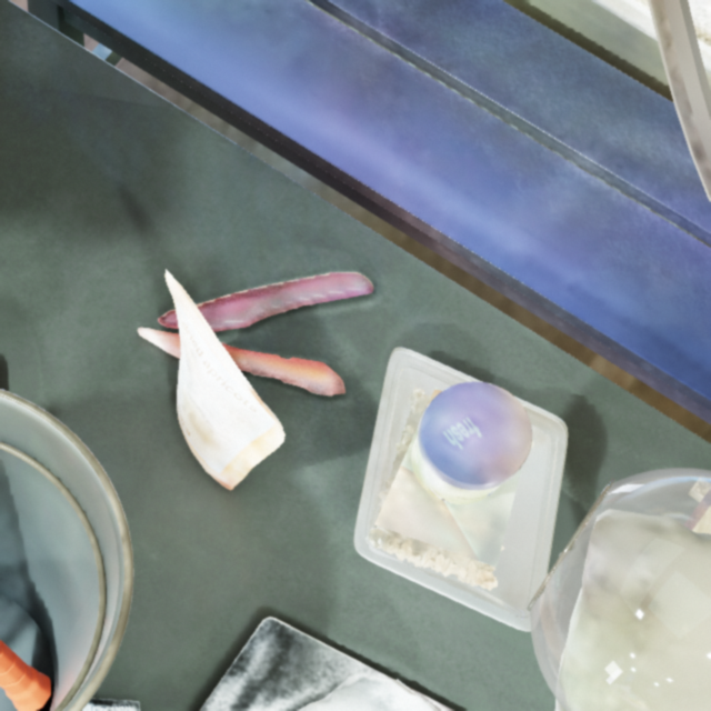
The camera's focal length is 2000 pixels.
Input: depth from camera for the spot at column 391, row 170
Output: 7.0ft
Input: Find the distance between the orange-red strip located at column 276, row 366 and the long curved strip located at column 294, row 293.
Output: 0.2ft
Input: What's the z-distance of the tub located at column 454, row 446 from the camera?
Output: 5.0ft
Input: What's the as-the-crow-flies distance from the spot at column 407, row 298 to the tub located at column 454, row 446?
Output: 0.7ft
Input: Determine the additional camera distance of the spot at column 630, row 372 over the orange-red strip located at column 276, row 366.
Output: 1.6ft
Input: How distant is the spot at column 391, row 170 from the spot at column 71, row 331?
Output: 1.8ft
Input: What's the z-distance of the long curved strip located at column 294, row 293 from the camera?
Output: 5.6ft
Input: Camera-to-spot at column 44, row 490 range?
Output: 4.6ft
